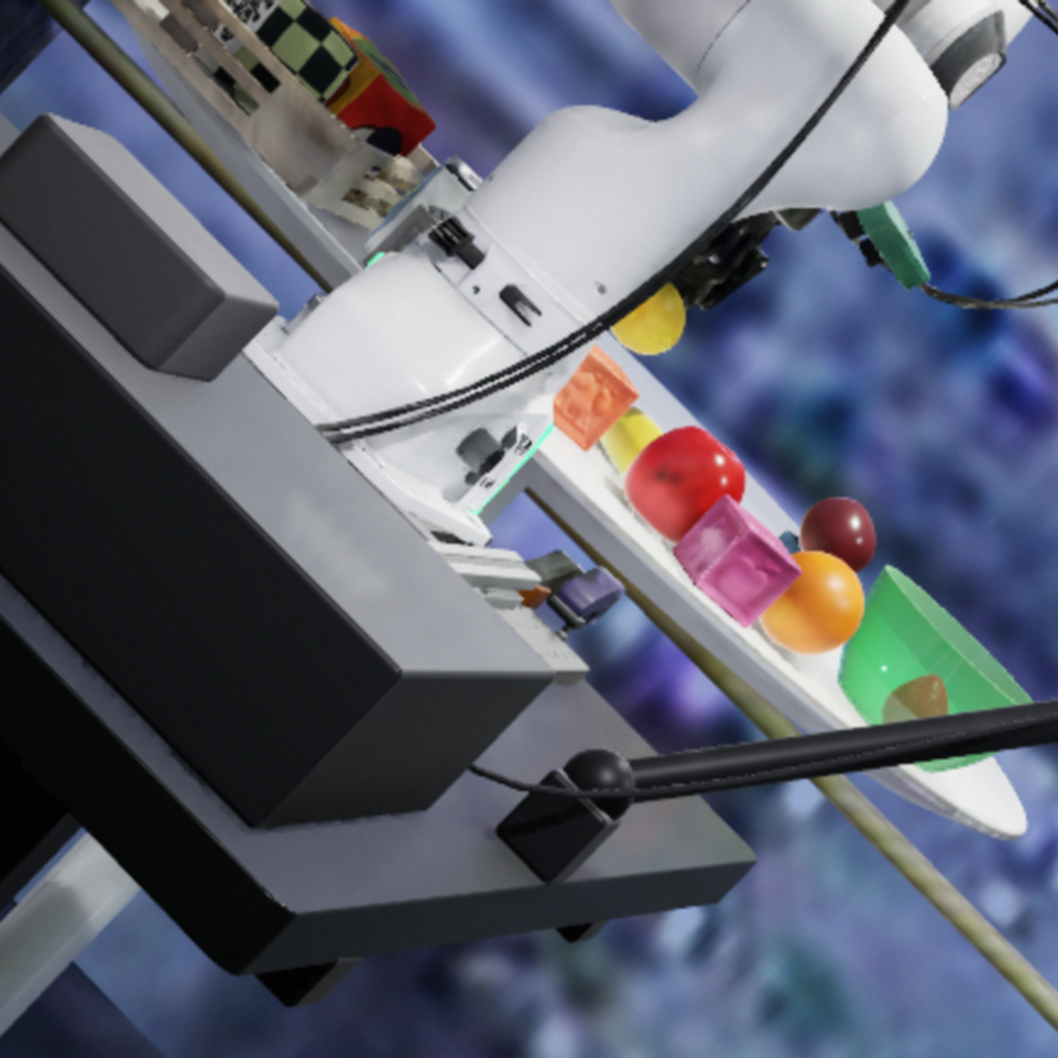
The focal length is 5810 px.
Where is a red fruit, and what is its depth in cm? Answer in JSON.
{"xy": [669, 478], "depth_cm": 379.2}
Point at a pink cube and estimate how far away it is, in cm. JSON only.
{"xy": [748, 581], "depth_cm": 376.5}
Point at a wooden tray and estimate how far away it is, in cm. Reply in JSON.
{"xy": [309, 133], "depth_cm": 375.1}
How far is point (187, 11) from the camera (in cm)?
377.2
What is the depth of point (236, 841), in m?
2.466
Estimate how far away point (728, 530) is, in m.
3.769
